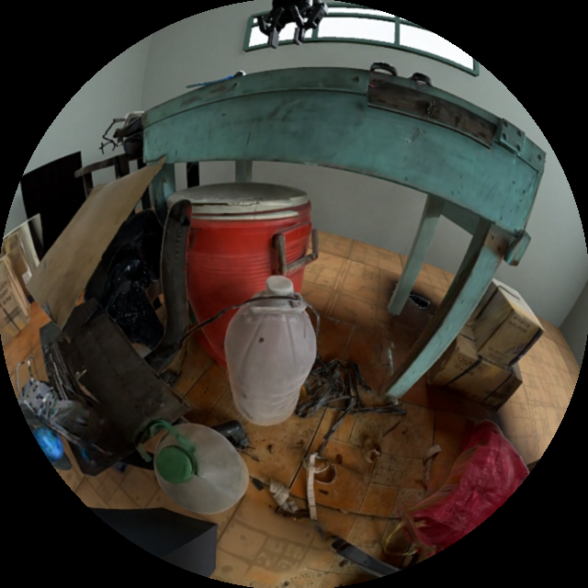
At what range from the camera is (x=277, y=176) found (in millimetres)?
1465

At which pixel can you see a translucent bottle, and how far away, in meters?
(255, 354), 0.285 meters

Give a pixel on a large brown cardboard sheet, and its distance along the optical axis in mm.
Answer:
[104,219], 300 mm

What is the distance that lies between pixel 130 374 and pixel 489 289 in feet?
3.003

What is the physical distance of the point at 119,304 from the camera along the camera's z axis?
33.1 centimetres

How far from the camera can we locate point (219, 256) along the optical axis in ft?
1.125

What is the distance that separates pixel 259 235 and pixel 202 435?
329 millimetres

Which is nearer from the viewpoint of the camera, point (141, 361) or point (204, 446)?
point (204, 446)

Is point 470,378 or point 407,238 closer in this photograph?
point 470,378

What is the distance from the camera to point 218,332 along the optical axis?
0.472 meters

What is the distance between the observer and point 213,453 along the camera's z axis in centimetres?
19.5

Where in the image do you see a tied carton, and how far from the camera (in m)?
(505, 324), 0.340 m

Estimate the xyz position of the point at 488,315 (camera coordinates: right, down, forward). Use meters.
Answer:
(0.601, 0.067, 0.426)

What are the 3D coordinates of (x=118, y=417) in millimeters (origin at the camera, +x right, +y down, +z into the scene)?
(-214, 151, 150)

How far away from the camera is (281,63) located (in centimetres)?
84.3

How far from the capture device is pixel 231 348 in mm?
302

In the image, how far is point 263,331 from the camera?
0.940 ft

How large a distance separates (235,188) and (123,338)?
1.385ft

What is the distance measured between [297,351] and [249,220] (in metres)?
0.222

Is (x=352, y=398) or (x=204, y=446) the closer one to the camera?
(x=204, y=446)
